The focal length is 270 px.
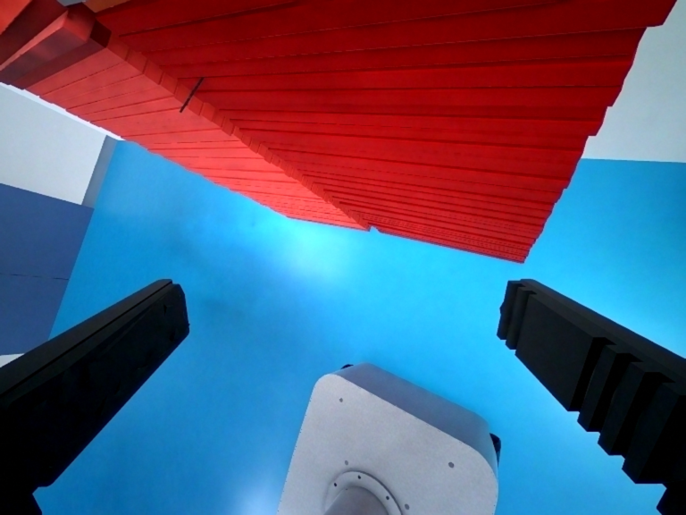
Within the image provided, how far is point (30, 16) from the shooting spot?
1.210 ft

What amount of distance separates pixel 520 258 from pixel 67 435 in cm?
103.0

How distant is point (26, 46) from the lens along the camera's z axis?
0.442m

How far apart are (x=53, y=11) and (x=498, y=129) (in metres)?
0.574

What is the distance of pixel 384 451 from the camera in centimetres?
75.2

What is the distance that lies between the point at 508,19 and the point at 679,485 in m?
0.261

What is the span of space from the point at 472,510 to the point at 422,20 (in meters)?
0.922

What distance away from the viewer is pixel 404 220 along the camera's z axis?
863 millimetres

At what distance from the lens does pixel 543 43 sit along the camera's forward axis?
7.97 inches

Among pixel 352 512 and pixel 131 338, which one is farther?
pixel 352 512

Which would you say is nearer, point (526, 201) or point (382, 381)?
point (526, 201)

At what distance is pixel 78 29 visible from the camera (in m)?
0.348

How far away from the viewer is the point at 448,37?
218 mm

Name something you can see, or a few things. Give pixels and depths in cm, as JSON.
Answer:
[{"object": "red trays", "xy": [408, 161], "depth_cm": 45.5}]

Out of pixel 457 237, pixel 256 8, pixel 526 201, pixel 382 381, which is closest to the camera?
pixel 256 8

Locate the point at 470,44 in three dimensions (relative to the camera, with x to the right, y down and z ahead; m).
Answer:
(0.104, -0.175, 0.221)

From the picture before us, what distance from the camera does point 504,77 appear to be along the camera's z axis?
23.6 cm

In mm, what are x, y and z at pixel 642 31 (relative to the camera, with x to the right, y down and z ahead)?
(196, -147, 176)
